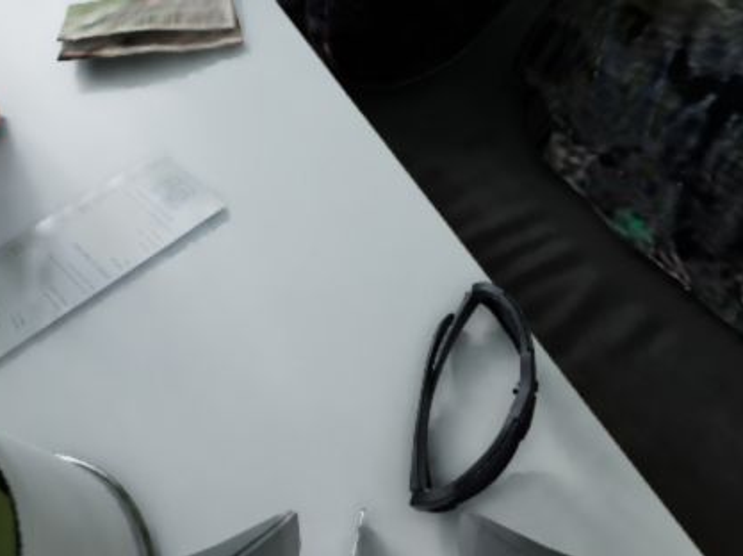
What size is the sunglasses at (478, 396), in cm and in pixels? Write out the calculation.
Actual span ≈ 12.3 cm
Edge pixels: (460, 503), (497, 285)
Apparent span = √((497 − 460)² + (503 − 285)²) = 221 px
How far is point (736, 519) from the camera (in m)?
0.445
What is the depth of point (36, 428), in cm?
27.4
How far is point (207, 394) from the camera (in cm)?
28.5
